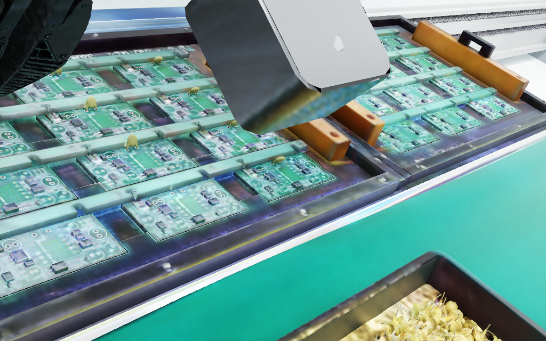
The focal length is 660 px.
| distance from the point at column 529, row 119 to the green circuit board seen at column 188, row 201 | 0.405 meters |
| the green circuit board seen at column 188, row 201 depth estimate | 0.375 meters |
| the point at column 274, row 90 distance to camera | 0.176 meters |
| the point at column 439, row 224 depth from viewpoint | 0.426 meters |
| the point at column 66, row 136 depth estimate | 0.389 meters |
